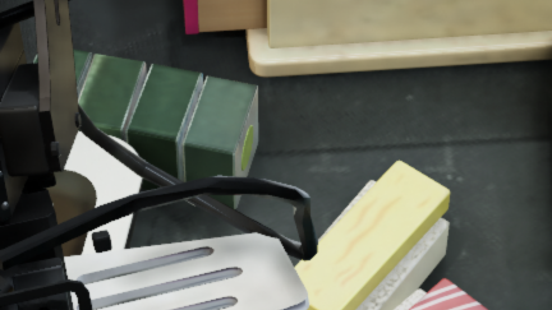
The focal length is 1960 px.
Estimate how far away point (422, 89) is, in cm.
81.5
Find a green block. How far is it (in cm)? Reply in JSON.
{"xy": [211, 151], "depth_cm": 74.6}
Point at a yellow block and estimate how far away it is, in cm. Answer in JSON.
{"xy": [349, 246], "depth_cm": 72.1}
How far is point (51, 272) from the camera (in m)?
0.462
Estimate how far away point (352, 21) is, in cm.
80.4
